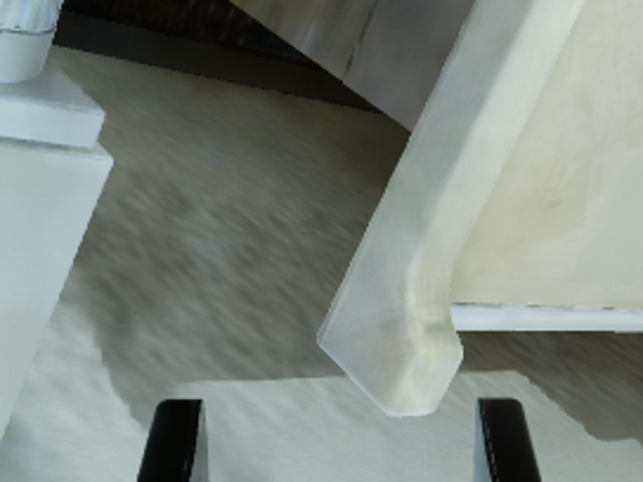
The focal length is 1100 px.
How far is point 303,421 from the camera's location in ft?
1.645

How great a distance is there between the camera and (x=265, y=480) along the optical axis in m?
0.448

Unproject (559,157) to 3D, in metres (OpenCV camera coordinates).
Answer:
(0.070, -0.025, 0.321)

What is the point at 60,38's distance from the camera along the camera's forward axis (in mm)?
882

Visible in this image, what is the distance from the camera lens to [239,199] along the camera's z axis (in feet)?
2.375

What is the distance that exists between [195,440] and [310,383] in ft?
1.251

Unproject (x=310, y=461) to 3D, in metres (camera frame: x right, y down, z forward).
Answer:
(-0.004, 0.093, 0.474)

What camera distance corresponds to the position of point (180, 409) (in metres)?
0.163

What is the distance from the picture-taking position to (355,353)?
312 millimetres

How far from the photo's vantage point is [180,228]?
64.1 cm

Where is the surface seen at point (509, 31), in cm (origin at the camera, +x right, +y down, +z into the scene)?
(4.8, -5.4, 28.0)

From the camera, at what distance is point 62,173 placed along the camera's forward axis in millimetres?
329

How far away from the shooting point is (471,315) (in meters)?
0.335
